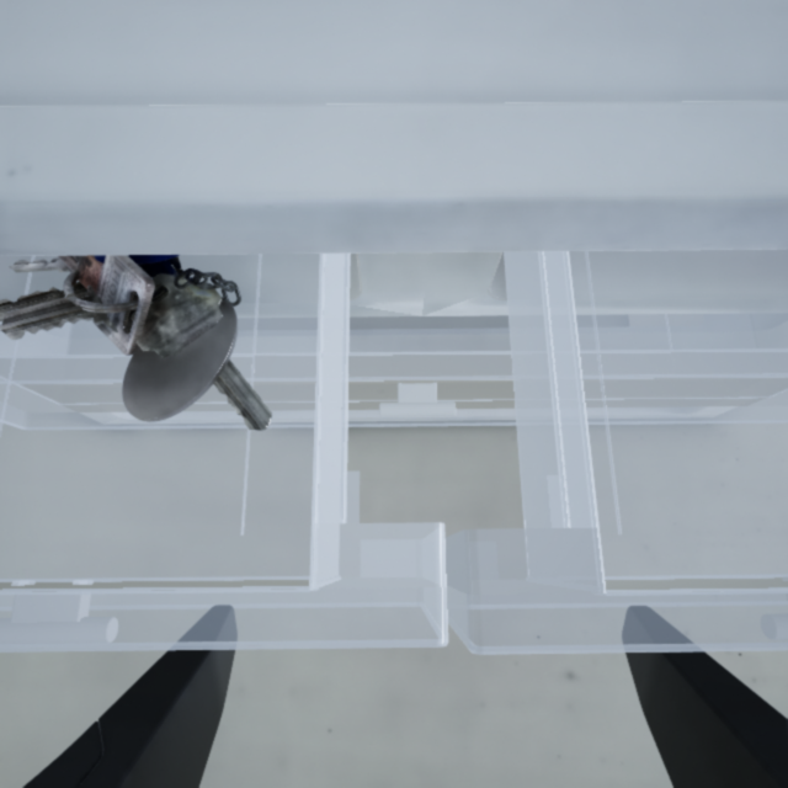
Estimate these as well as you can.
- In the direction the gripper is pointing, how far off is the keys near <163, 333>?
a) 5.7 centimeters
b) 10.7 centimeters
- a
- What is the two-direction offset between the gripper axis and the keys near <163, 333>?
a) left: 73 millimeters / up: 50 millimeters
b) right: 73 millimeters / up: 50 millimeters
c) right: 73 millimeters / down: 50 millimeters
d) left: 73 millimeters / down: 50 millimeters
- a
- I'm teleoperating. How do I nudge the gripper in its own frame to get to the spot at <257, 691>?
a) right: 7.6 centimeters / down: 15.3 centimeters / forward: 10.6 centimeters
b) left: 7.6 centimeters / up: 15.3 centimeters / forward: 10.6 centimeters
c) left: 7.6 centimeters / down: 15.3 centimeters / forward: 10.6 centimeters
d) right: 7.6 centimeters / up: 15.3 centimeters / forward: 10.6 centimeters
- c
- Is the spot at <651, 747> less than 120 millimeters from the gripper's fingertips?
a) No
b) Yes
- a
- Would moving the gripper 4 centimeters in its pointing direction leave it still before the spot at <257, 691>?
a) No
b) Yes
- b
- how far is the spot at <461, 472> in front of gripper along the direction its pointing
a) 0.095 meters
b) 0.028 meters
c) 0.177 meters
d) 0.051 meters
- c
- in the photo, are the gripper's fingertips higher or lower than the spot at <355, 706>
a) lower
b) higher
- b
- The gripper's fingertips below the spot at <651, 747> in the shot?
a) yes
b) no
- b
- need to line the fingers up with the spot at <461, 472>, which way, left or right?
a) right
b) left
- a
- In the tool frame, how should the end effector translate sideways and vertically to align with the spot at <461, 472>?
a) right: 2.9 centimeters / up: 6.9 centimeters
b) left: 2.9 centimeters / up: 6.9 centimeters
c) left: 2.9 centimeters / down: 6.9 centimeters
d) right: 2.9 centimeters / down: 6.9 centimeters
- d
